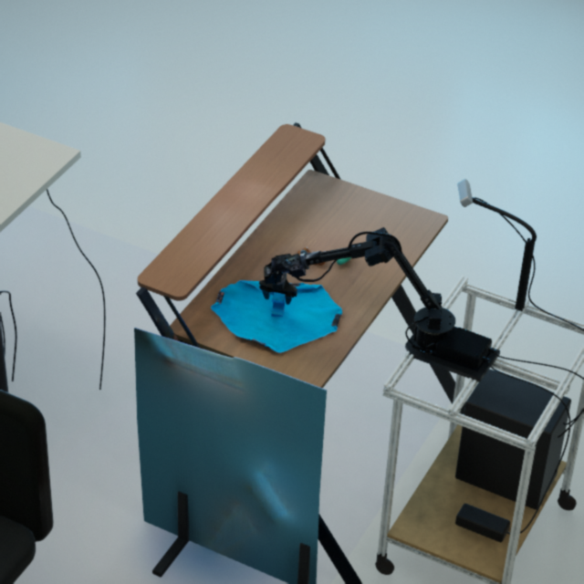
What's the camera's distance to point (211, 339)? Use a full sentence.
The camera is separated from point (211, 339) by 4.44 m.
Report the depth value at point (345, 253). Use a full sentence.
Point (345, 253) appears at a camera distance of 4.30 m.
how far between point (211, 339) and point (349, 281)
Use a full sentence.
The 3D distance between point (211, 339) and point (349, 281) comes to 0.44 m.
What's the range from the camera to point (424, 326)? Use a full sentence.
The estimated depth of point (424, 326) from the camera is 4.40 m.
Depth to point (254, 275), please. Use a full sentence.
From the viewpoint of this photo, point (254, 275) is 4.64 m away.
